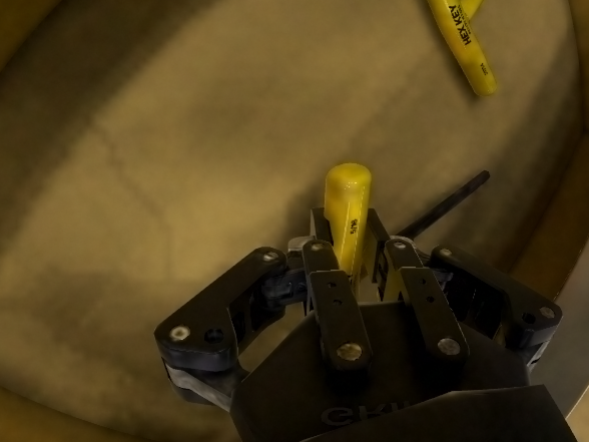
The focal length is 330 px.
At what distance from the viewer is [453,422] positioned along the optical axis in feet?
0.12

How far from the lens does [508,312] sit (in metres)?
0.09

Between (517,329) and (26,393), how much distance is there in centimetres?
25.2

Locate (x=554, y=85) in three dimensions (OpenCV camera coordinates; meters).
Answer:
(0.325, -0.166, 0.303)

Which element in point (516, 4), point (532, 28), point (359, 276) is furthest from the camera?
point (532, 28)

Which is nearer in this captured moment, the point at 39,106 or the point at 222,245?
the point at 39,106

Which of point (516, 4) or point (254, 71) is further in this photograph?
point (516, 4)

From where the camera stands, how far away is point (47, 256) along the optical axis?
125 millimetres

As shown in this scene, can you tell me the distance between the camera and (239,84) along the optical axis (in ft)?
0.47

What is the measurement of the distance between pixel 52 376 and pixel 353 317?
0.596 ft

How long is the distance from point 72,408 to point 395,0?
325 mm

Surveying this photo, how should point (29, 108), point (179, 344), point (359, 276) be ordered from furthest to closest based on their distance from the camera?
point (359, 276)
point (29, 108)
point (179, 344)

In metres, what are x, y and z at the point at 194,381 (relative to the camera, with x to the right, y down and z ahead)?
(-0.027, 0.044, 0.081)

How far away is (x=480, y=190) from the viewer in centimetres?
27.7

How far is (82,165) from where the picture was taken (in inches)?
4.76

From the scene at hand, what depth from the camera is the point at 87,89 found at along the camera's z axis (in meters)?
0.11

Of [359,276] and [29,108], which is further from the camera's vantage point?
[359,276]

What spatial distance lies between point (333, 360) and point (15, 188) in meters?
0.14

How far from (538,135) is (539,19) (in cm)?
13.6

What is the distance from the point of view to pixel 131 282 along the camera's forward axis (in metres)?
0.15

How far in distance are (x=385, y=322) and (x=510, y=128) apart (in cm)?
28.4

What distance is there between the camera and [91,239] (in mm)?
134

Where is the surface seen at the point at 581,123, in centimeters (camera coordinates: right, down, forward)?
(49.2, -16.4, 40.4)
